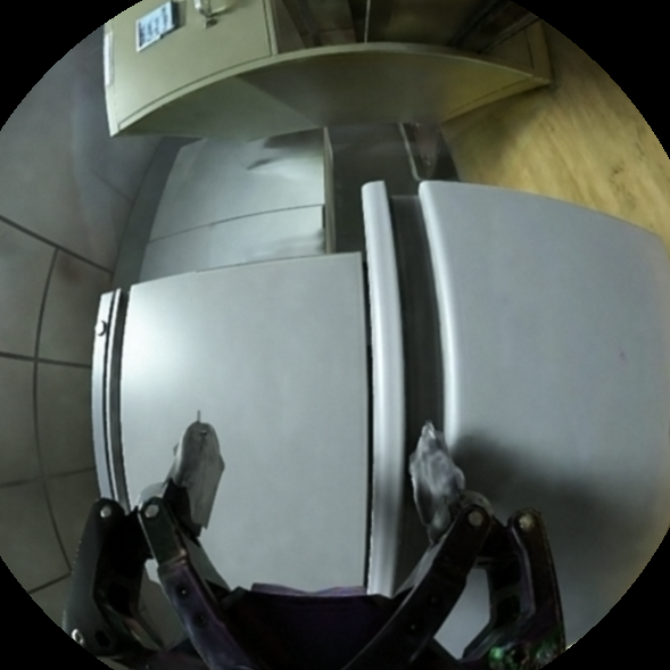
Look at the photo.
[request] So how far away from us is the point at [300, 71] in this picture? Roughly is fine. Spell it out.
[reply] Twenty-eight centimetres
[request] the point at [175, 505] further from lens than the point at [609, 290]
True or false?
[reply] False
[request] Any idea how far the point at [609, 290] is from the point at [300, 71]? Roughly is fine. Spell it out.
[reply] Forty-nine centimetres
[request] Which is more close to camera, the point at [278, 507] or the point at [203, 362]?
[reply] The point at [278, 507]
[request] How far from the camera would you say the point at [108, 396] is? Roughly is fine. Spell it out.
[reply] Twenty-three centimetres
[request] Quick one: depth of the point at [108, 487]? Roughly is fine. Spell it out.
[reply] Twenty-one centimetres
[request] Measure how far the point at [108, 487] and the point at [108, 396] are from each other. Roughly is fine. Spell it out.
[reply] Twelve centimetres
[request] Could you work out the distance between the point at [175, 505] and the point at [278, 507]? Roughly is fine. Spell it out.
[reply] Fifteen centimetres
